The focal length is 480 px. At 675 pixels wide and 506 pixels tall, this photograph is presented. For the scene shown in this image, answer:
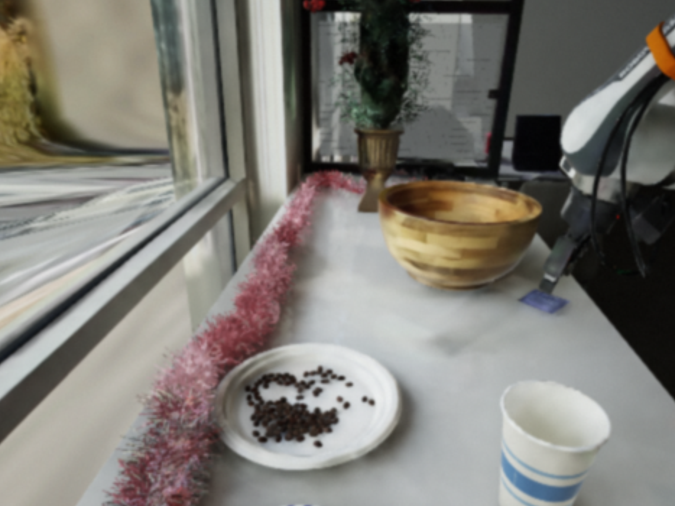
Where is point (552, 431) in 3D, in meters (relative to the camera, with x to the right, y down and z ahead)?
(0.207, 0.172, 0.456)

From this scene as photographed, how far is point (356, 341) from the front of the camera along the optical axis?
71.8 cm

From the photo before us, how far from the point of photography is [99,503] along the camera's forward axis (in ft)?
1.51

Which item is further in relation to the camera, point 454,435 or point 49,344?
point 49,344

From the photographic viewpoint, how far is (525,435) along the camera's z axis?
0.39 metres

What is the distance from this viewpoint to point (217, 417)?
1.696 ft

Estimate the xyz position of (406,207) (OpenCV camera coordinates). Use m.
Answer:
(0.146, -0.095, 1.007)

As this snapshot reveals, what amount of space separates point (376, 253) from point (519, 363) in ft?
1.42

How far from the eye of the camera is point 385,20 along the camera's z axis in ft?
3.61

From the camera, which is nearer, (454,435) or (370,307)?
(454,435)

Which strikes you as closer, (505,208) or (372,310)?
(372,310)

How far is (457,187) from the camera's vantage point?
101.8 cm

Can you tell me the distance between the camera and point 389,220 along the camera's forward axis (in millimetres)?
844

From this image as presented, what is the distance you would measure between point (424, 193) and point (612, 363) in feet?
1.62

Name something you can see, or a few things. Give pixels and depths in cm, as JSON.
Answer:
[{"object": "blue packet", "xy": [538, 301], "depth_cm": 82.1}, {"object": "white patterned paper cup", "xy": [541, 419], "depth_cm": 45.8}, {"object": "red tinsel garland", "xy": [174, 489], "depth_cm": 41.9}, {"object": "white plate", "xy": [370, 376], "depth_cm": 61.6}, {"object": "potted plant", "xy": [376, 106], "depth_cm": 118.4}, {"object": "large wooden bowl", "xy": [474, 243], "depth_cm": 77.2}]

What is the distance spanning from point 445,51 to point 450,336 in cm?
111.5

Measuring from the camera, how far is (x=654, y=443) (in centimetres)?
53.1

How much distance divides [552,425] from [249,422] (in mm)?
326
